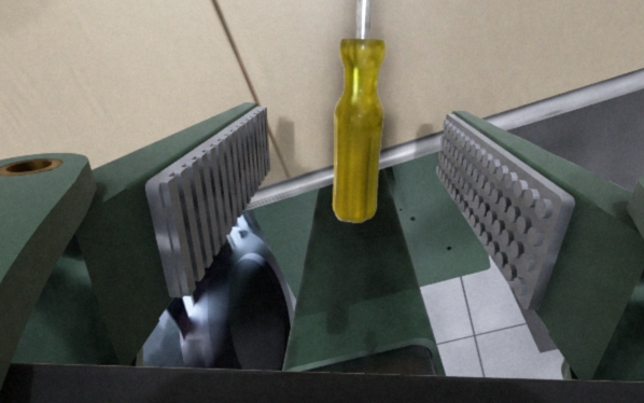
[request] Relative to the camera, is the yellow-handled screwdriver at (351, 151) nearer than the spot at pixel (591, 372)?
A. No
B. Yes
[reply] A.
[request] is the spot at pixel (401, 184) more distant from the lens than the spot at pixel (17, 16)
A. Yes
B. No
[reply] A.
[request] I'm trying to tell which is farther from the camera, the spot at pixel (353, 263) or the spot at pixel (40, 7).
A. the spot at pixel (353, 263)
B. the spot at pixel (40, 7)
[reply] A.
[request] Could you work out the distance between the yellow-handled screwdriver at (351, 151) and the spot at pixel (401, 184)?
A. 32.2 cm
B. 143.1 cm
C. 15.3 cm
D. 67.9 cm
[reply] D.
